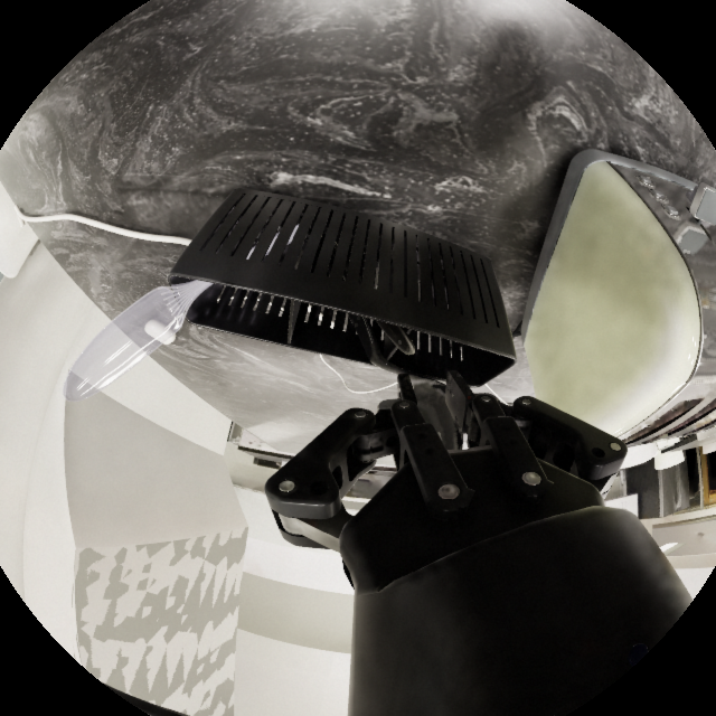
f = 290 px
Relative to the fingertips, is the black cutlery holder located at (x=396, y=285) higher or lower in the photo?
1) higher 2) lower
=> 1)
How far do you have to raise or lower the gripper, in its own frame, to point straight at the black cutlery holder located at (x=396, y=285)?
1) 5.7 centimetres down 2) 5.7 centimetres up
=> 2)
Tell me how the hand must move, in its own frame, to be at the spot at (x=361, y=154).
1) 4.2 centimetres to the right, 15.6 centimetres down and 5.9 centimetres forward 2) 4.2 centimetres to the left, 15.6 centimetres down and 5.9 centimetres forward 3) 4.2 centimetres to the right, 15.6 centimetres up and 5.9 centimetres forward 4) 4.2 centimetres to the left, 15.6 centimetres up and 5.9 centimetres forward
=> 4)
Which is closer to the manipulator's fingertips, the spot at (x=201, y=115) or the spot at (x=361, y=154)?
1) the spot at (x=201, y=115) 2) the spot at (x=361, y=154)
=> 2)
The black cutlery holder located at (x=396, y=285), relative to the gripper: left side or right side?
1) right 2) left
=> 2)
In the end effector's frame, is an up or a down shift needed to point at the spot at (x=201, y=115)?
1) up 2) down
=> 1)
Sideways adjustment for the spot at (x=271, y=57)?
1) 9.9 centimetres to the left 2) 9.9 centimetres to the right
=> 1)
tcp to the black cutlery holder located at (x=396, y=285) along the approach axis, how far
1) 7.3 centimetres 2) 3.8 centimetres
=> 2)
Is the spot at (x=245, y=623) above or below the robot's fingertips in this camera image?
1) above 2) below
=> 2)
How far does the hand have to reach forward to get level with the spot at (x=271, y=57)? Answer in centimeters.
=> 0.8 centimetres
